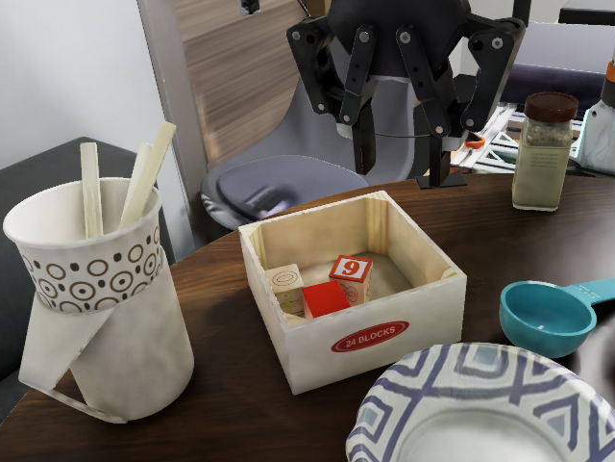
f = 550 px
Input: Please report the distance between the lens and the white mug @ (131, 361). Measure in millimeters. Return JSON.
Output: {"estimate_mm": 337}
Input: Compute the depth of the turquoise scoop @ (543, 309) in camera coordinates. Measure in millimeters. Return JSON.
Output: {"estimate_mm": 409}
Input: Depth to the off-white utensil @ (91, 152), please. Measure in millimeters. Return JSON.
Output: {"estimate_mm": 352}
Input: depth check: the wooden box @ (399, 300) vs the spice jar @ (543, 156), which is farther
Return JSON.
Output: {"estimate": "spice jar"}
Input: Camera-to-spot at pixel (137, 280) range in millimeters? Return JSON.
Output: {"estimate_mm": 320}
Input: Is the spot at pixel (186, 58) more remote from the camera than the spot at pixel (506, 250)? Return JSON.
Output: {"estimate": true}
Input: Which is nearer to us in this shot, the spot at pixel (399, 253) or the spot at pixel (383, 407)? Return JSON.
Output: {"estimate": "spot at pixel (383, 407)"}
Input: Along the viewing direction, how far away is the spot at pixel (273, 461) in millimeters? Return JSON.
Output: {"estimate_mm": 338}
